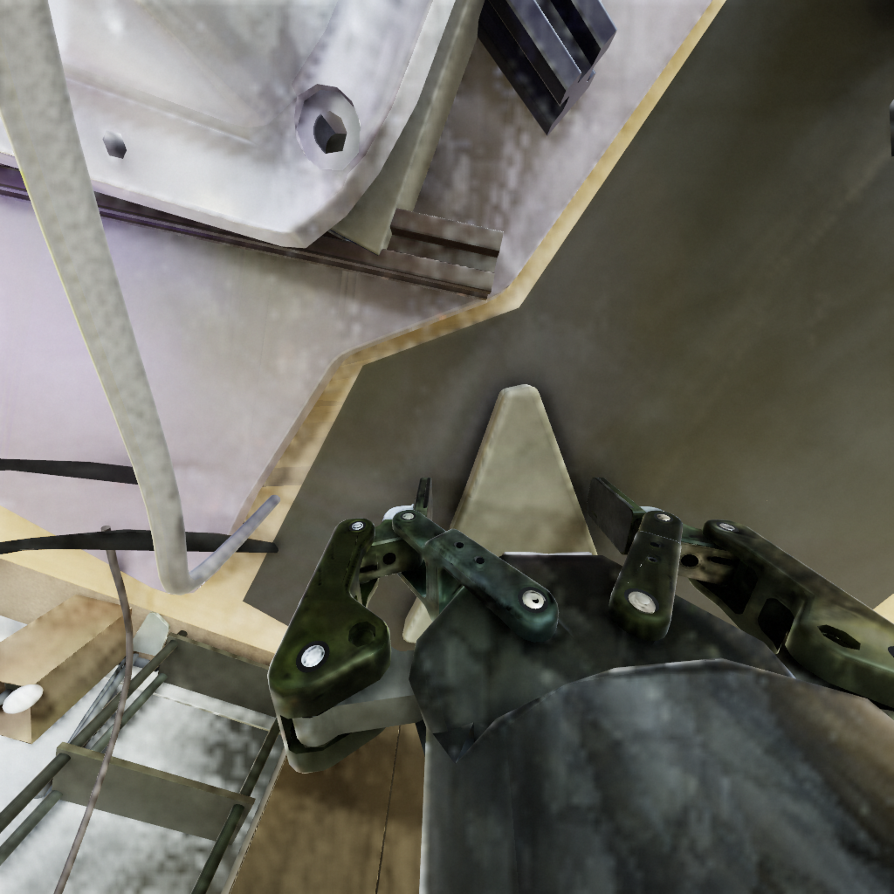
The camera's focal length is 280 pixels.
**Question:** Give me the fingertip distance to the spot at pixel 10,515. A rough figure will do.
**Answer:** 32 cm.

